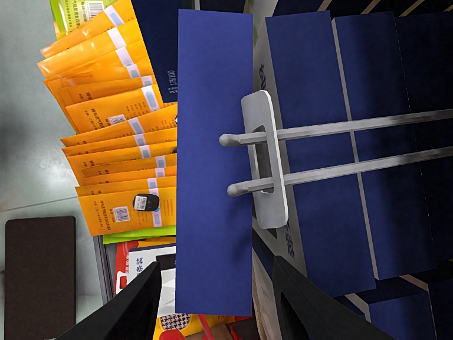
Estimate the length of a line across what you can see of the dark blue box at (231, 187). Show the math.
Real size ≈ 12.6 cm
Edges: (230, 315), (234, 13)
Size in pixels = sqrt((234 - 230)^2 + (315 - 13)^2) = 302 px
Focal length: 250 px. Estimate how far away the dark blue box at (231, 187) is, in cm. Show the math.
Depth = focal length * real size / size in pixels = 250 * 12.6 / 302 = 10.4 cm
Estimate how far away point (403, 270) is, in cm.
11.6
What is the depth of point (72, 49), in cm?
39.3
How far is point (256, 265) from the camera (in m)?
0.212
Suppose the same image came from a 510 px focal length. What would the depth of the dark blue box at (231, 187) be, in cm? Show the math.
Depth = focal length * real size / size in pixels = 510 * 12.6 / 302 = 21.3 cm
